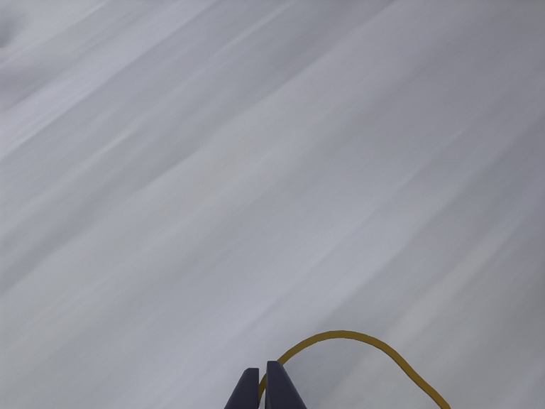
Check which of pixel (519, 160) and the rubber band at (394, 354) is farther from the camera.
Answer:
pixel (519, 160)
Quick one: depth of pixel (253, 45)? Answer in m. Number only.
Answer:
0.242
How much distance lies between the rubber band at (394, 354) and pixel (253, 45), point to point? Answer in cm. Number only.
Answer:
18.6
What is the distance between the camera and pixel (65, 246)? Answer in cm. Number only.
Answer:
20.3
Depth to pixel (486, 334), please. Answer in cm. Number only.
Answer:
19.5
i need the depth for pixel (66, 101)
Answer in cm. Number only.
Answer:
22.8
